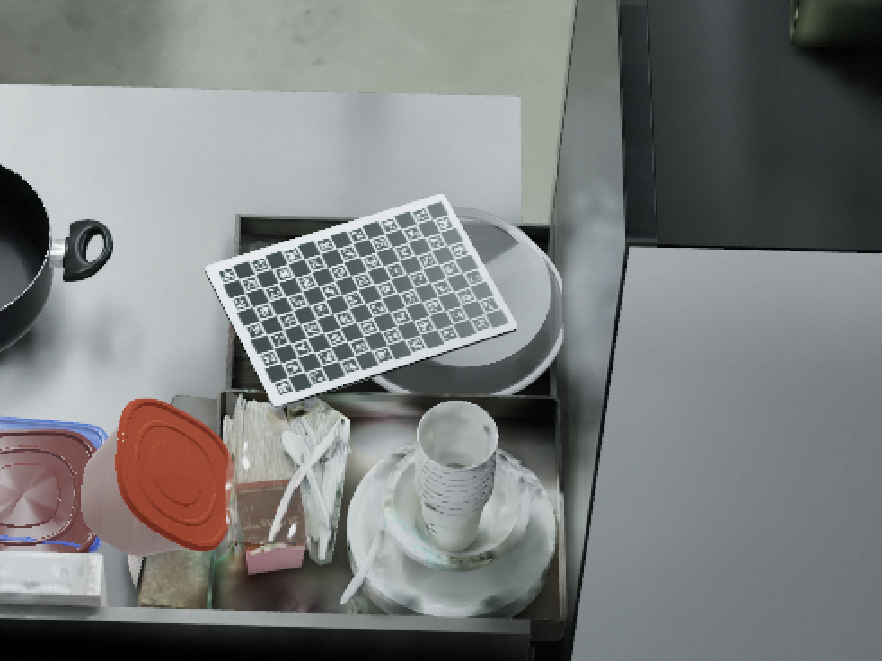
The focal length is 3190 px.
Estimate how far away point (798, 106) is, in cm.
291.6
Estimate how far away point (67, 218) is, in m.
3.78
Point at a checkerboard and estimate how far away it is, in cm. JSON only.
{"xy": [335, 281], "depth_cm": 359.4}
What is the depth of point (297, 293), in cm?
357.9
